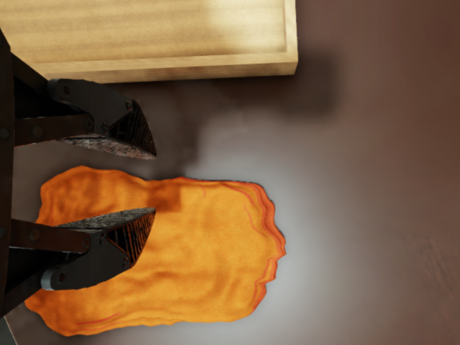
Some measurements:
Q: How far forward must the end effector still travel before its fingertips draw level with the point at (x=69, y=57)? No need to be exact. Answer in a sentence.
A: Depth-wise, along the approach, the point at (x=69, y=57) lies in front of the fingers by 2 centimeters.
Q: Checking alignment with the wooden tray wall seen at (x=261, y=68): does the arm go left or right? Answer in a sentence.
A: From the hand's current position, the wooden tray wall seen at (x=261, y=68) is to the right.
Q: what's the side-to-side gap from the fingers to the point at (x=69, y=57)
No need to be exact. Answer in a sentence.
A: Laterally, the point at (x=69, y=57) lies away from the gripper tips by 8 centimeters left.
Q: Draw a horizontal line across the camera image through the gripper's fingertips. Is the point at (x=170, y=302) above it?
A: No.
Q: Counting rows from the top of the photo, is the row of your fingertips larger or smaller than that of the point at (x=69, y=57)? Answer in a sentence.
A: The row number is larger for the fingertips.
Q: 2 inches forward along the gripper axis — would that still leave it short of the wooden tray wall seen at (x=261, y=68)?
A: no
